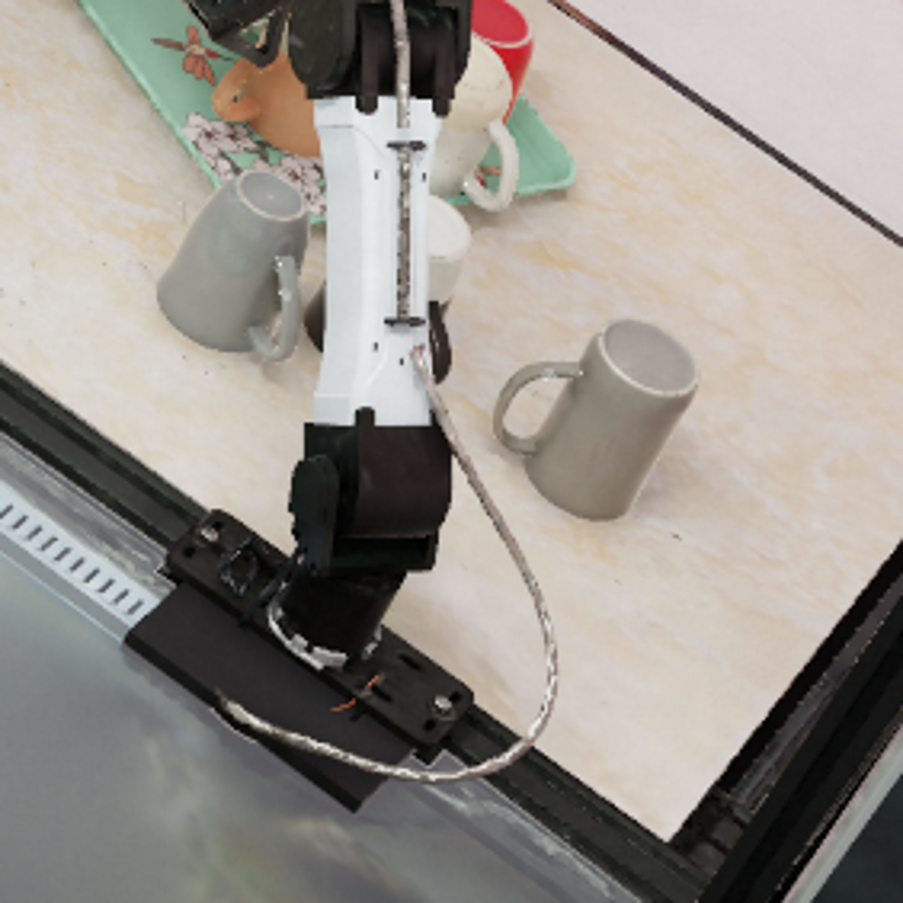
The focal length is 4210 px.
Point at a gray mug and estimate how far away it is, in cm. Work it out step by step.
Position in the image: (593, 408)
Edge pixels: (541, 494), (640, 319)
Size in pixels = √((640 − 541)² + (494 − 319)²) = 201 px
Physical size ≈ 13.2 cm
Distance from the camera = focal length × physical size ÷ size in pixels = 4210 × 13.2 ÷ 201 = 276.5 cm
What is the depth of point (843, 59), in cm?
316.9
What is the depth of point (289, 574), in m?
2.556
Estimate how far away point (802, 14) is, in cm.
316.8
